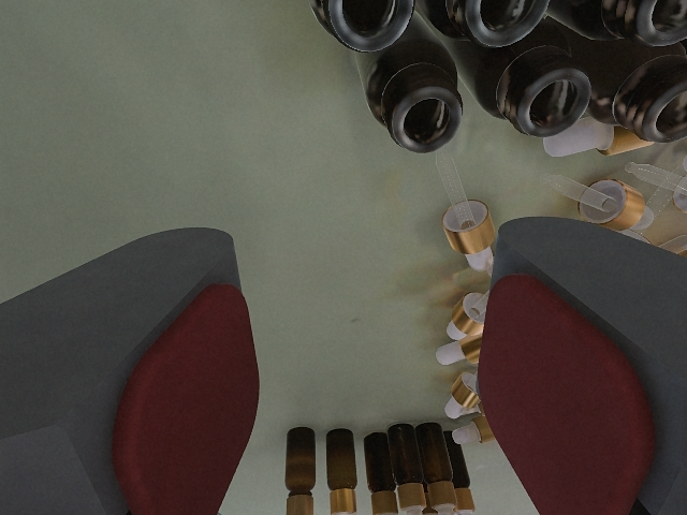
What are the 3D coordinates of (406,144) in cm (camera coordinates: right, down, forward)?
(1.4, -2.6, 9.1)

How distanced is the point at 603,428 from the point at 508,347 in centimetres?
1.9

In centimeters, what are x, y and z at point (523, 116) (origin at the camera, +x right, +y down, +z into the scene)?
(4.0, -3.1, 8.8)

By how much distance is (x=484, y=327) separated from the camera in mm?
68

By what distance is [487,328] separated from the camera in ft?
0.220

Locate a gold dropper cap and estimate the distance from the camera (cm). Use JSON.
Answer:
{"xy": [476, 226], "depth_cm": 16.3}

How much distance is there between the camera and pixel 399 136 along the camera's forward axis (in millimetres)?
90

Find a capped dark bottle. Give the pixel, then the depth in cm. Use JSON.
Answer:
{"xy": [399, 437], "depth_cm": 32.3}

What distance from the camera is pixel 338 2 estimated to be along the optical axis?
71mm

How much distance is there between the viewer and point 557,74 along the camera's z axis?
8.2 cm

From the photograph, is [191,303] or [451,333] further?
[451,333]

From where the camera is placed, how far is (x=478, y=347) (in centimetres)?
22.9

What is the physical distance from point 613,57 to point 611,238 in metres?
0.063

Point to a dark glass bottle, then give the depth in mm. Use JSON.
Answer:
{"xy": [410, 91], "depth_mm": 85}

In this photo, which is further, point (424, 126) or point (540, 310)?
point (424, 126)

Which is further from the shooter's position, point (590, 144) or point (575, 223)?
point (590, 144)

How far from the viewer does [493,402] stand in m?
0.068

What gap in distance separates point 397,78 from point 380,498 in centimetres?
31.3

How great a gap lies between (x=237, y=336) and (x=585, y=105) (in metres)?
0.087

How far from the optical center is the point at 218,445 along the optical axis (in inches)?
2.27
